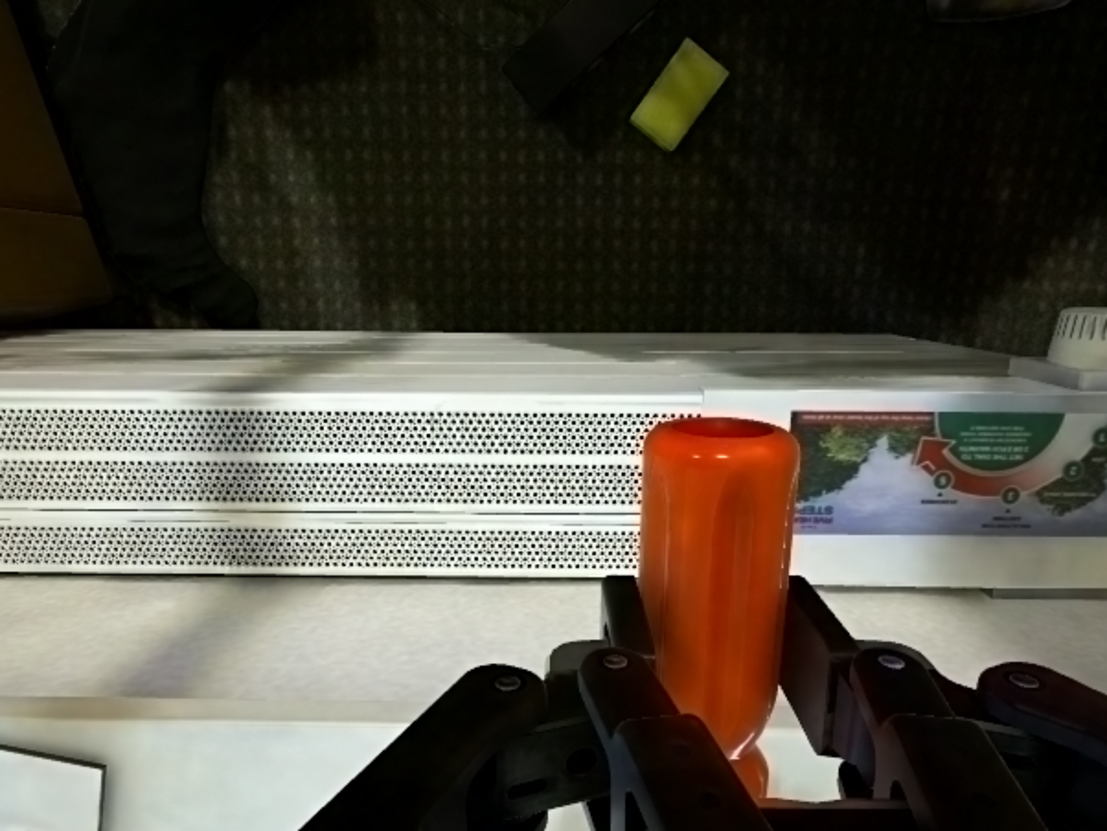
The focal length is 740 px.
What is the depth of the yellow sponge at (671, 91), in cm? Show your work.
Actual span ≈ 6.7 cm
Endpoints: (656, 80), (700, 111)
Span in pixels = sqrt((700 - 656)^2 + (111 - 80)^2) = 54 px
Distance = focal length * actual span / span in pixels = 740 * 6.7 / 54 = 91.8 cm
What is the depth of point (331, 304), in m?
1.02
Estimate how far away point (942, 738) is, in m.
0.09
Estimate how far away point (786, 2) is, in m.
0.92
